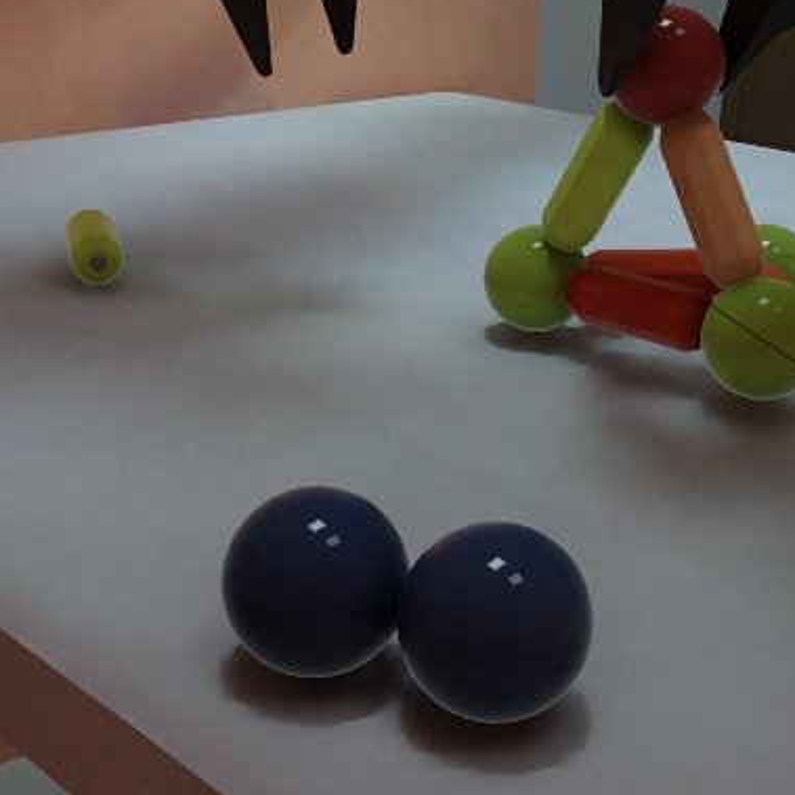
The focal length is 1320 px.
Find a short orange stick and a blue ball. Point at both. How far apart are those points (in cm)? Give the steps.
Short orange stick: pixel (712, 196), depth ≈ 37.1 cm
Blue ball: pixel (311, 577), depth ≈ 22.6 cm
Difference in the image plane ≈ 12.4 cm
Depth difference = 37.1 - 22.6 = 14.5 cm
Straight-line distance = √(difference in the image plane² + depth difference²) = √(12.4² + 14.5²) = 19.1 cm
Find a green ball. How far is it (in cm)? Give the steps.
Pixel: (747, 357)
Opposite edges: (763, 278), (763, 400)
Span in pixels = 400 - 278 = 122 px
Real span ≈ 3.4 cm
Depth = focal length · real span / span in pixels = 1320 · 3.4 / 122 = 36.8 cm
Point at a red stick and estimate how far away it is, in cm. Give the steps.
Pixel: (678, 328)
Opposite edges: (629, 335), (644, 276)
Span in pixels = √((644 - 629)² + (335 - 276)²) = 61 px
Real span ≈ 1.8 cm
Depth = focal length · real span / span in pixels = 1320 · 1.8 / 61 = 39.0 cm
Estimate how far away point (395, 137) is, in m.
0.762
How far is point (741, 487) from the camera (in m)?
0.331
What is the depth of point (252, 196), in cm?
60.6
